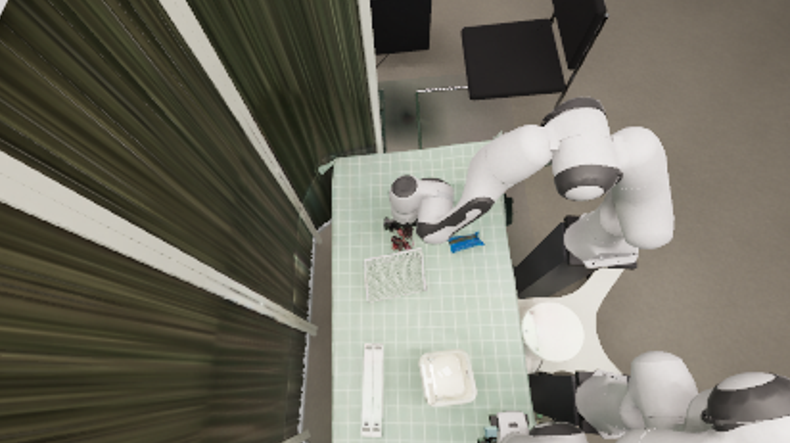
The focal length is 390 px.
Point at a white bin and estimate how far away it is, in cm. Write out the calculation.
Position in the image: (436, 369)
Edges: (443, 351), (452, 404)
Apparent size = sqrt((452 - 443)^2 + (404 - 351)^2) = 54 px
Real size: about 15.7 cm
Distance = focal length * real size / apparent size = 390 * 15.7 / 54 = 113.4 cm
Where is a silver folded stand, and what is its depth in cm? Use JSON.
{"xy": [374, 369], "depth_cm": 125.3}
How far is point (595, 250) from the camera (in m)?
1.206
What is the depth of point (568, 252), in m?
1.302
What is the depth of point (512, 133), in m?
0.821
